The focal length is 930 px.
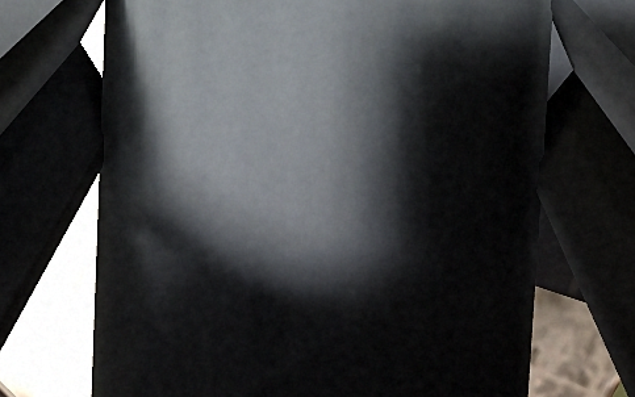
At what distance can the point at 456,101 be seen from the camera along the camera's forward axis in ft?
0.330

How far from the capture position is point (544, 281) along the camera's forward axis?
0.238 m

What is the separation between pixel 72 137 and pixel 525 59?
4.8 cm

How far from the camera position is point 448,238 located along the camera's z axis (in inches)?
4.02

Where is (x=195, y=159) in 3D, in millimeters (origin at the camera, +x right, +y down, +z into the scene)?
(-13, -4, 101)

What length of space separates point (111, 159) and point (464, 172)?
38mm

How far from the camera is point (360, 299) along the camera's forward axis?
0.337 feet

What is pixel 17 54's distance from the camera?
0.229ft

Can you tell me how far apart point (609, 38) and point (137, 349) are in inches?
2.32

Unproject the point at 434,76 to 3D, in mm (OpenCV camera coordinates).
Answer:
(13, -13, 100)

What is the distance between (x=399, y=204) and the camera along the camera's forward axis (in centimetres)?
10.2

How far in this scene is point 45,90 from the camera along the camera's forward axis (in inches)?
3.63

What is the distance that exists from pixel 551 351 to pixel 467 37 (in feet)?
0.563

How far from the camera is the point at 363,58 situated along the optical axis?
0.100m

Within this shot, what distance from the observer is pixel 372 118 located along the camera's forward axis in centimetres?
10.1

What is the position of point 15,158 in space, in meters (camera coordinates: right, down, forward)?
(-0.027, -0.004, 0.081)
